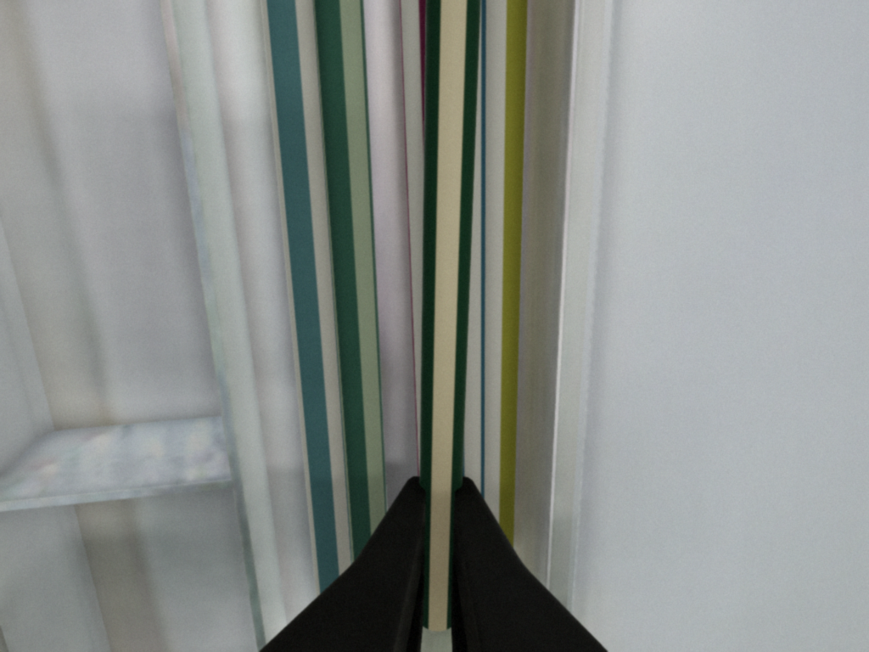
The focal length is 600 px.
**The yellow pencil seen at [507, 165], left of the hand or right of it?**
Right, judging by the image.

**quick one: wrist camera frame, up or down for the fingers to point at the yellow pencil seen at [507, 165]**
Move up in the image.

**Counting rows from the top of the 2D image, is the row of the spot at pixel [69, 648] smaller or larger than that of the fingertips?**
The row number is larger for the spot at pixel [69, 648].

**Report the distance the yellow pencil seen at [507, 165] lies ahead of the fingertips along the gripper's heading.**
Close to 1.0 cm.

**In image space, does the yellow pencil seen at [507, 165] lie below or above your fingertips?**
In the image, the yellow pencil seen at [507, 165] is above the fingertips.

